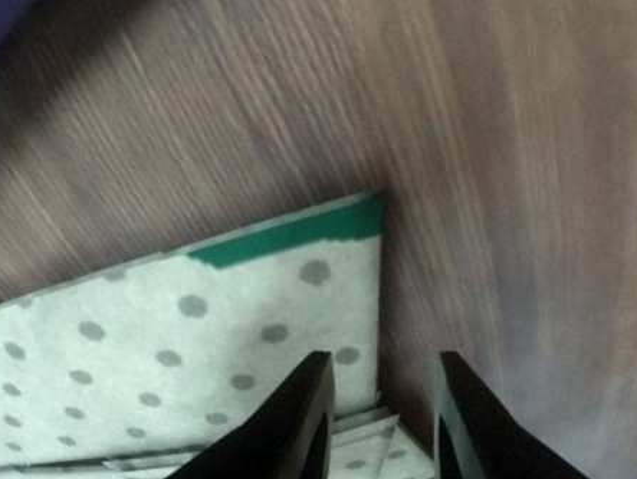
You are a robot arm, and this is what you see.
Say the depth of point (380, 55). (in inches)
3.9 inches
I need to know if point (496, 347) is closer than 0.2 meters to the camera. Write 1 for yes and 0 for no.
1
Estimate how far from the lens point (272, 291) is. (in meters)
0.124 meters
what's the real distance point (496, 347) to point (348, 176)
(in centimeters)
9.5 centimeters
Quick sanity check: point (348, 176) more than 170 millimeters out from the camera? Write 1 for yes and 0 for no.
0
